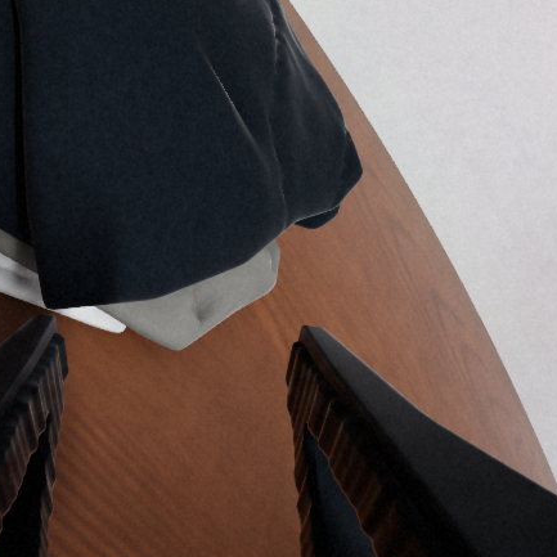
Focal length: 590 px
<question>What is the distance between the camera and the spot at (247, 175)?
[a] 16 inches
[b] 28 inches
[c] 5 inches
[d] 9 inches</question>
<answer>d</answer>
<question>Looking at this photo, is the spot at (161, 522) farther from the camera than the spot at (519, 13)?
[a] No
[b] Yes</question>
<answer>a</answer>
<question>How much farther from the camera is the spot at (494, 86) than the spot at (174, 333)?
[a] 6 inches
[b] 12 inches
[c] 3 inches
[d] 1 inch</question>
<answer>b</answer>
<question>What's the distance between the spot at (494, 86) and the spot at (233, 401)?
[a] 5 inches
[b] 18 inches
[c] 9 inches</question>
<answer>b</answer>
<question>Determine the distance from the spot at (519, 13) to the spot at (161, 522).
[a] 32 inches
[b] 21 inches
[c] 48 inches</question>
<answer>b</answer>
